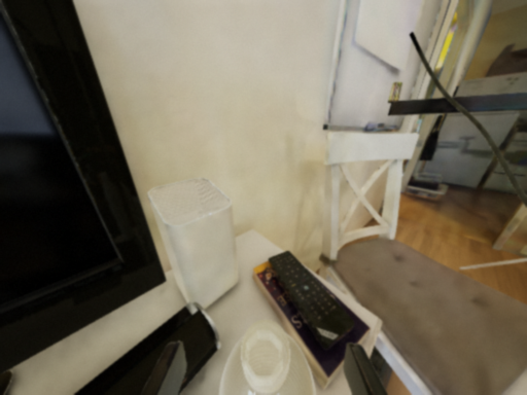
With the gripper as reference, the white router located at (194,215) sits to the left.
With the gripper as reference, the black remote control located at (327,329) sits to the right.
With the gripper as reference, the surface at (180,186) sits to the left.
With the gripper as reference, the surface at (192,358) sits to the left.
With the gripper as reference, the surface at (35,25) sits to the left.
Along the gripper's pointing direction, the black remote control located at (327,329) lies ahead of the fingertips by 0.085 metres.
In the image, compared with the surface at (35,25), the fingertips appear lower.
